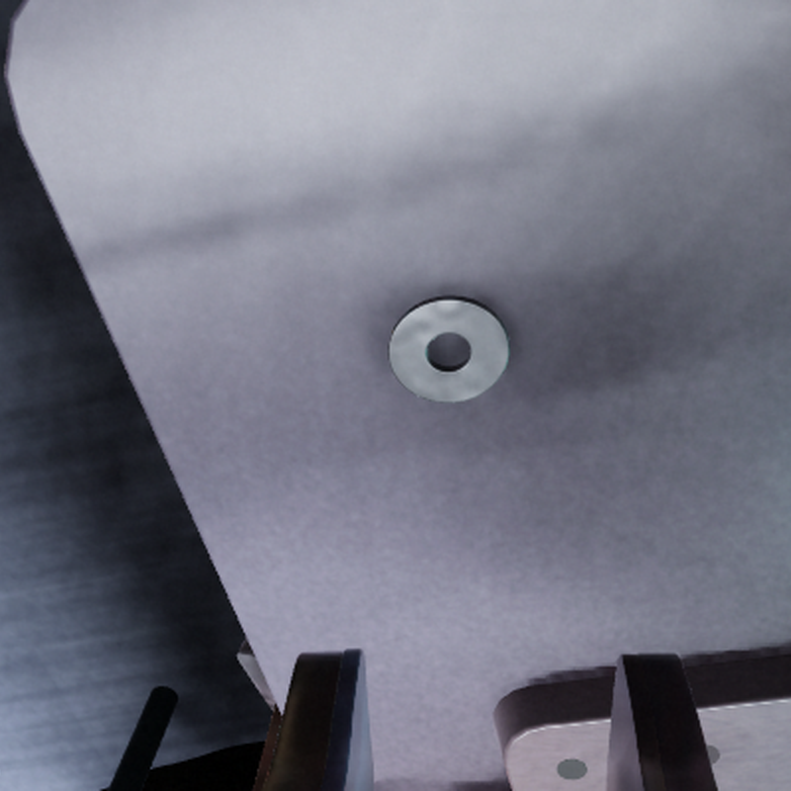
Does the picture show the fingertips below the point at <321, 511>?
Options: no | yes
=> yes
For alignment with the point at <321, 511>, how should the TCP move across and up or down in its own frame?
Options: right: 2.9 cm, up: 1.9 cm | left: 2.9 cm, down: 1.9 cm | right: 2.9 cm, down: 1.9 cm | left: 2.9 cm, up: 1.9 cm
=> left: 2.9 cm, down: 1.9 cm
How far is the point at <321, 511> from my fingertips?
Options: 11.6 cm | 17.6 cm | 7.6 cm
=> 7.6 cm
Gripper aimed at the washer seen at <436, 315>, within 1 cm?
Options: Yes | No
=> No
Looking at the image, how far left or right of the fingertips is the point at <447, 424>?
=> left: 0.6 cm
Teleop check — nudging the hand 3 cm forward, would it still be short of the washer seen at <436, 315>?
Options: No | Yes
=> Yes
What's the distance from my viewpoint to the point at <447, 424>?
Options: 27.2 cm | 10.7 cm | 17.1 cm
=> 17.1 cm
